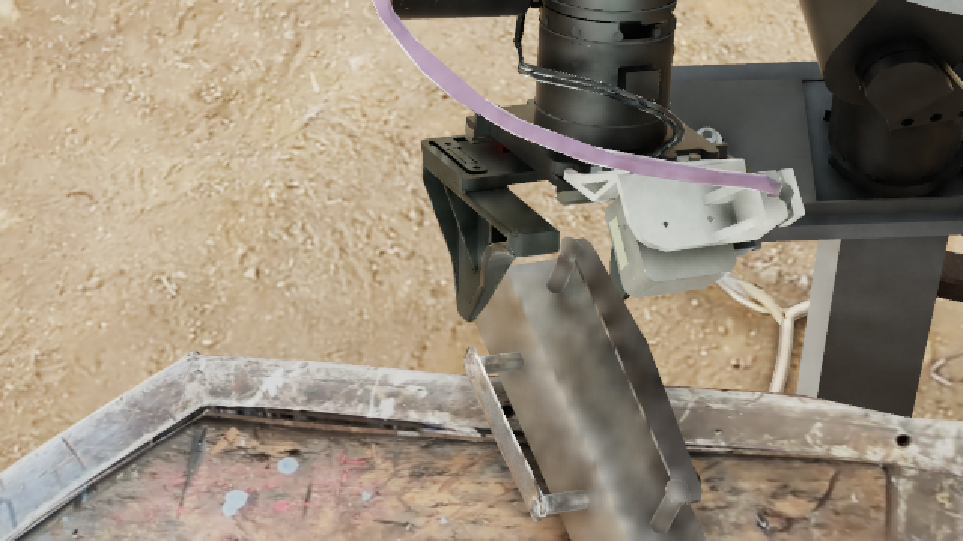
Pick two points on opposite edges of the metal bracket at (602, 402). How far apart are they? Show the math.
Real size ≈ 7.8 cm
Endpoints: (499, 447), (660, 378)
Size in pixels = √((660 − 499)² + (447 − 378)²) = 175 px
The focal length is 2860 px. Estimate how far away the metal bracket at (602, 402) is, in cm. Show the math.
Depth = focal length × real size ÷ size in pixels = 2860 × 7.8 ÷ 175 = 127.5 cm
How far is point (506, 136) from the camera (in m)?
1.218
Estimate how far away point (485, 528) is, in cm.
126.0
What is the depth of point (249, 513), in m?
1.266
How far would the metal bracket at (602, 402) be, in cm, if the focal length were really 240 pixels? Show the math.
Depth = focal length × real size ÷ size in pixels = 240 × 7.8 ÷ 175 = 10.7 cm
